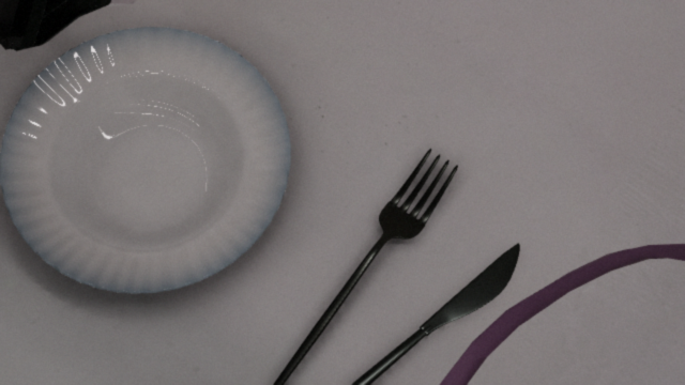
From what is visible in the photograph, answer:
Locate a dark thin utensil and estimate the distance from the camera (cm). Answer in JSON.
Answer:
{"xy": [395, 220], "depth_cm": 102.4}

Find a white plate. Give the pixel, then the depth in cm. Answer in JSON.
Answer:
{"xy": [164, 117], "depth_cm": 105.0}

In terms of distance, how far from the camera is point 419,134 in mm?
1051

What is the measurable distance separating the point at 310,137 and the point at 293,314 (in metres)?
0.121

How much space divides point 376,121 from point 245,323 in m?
0.160

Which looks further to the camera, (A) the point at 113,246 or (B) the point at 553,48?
(B) the point at 553,48

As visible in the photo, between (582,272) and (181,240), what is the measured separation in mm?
498

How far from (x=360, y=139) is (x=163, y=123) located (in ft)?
0.420

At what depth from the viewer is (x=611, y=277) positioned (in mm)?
1012

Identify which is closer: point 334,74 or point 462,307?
point 462,307

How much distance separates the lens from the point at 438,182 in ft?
3.406

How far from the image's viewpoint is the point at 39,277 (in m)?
1.016

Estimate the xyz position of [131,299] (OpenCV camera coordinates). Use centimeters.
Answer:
(-13.2, 6.7, 101.0)

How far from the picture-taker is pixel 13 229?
1.029 m

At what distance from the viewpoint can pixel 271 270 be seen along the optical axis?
101.6cm

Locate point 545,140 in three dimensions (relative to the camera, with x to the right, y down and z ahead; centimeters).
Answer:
(13.1, -3.4, 104.9)

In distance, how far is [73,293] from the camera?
1012 mm

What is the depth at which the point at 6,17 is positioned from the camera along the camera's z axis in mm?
931
